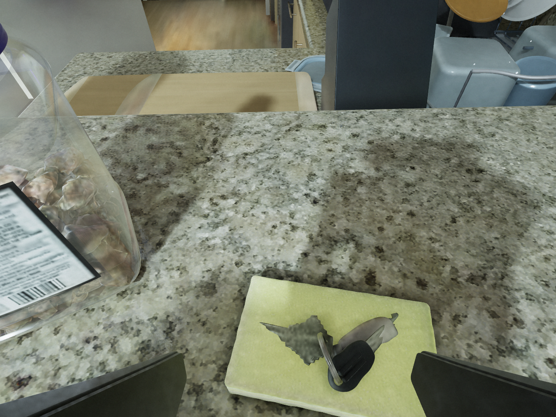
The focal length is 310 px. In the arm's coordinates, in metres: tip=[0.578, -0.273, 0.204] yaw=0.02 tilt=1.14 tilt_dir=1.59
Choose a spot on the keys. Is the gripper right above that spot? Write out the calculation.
Keys: at (347, 363)
Where the gripper would land: (290, 414)
Error right in the image ~ 0.030 m
Error up in the image ~ 0.020 m
Image right, in the arm's axes = (cos(yaw), sin(yaw)) = (cos(0.02), sin(0.02)) = (1.000, 0.020)
Image up, in the arm's axes = (-sin(yaw), cos(yaw)) = (-0.020, 1.000)
Move = error right * image right + error up * image up = 0.030 * (1.000, 0.020) + 0.020 * (-0.020, 1.000) = (0.030, 0.021) m
Target = tip + move = (0.578, -0.273) + (0.030, 0.021) = (0.608, -0.252) m
Distance to move = sqrt(0.030**2 + 0.021**2) = 0.037 m
Lined up (within 0.02 m)? 0.037 >= 0.02, so no
